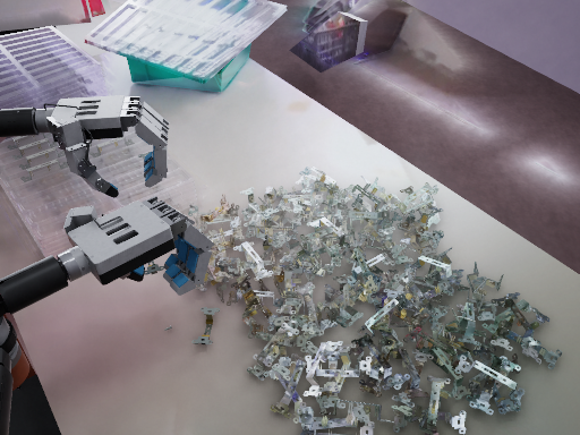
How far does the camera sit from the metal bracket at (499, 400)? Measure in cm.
85.8
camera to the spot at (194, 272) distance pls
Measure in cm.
86.5
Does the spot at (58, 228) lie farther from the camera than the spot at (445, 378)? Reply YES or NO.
YES
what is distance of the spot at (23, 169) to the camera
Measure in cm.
128.4
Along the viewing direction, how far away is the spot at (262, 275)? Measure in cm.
105.5
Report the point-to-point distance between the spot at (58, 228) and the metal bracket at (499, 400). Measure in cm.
84.9
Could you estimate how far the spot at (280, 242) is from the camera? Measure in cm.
112.5
